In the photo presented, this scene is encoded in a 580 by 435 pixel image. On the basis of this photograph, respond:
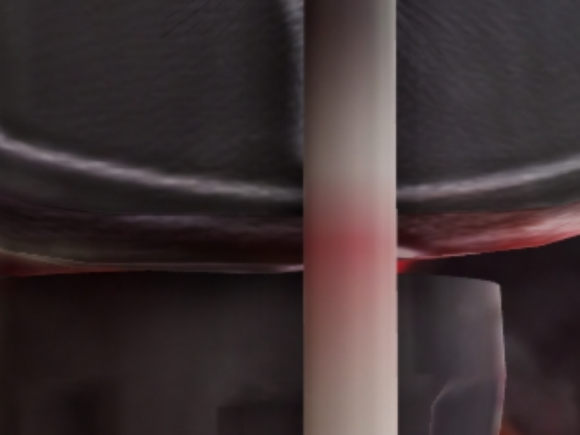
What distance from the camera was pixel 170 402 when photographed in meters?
0.144

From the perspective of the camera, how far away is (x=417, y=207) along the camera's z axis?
0.439 ft

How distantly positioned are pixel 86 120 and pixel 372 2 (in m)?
0.025

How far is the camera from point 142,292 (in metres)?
0.147

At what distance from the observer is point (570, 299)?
1.152ft

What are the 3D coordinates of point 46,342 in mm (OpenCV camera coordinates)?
(-24, 13, 151)

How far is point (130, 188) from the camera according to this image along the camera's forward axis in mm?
125

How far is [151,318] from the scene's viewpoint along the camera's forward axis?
146 millimetres

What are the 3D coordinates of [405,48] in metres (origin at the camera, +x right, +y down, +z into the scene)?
(0.010, -0.015, 0.134)

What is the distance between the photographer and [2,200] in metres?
0.122

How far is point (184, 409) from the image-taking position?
5.68 inches

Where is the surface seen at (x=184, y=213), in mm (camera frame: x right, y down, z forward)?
(-9, 0, 127)

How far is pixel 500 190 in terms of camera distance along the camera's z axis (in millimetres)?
136
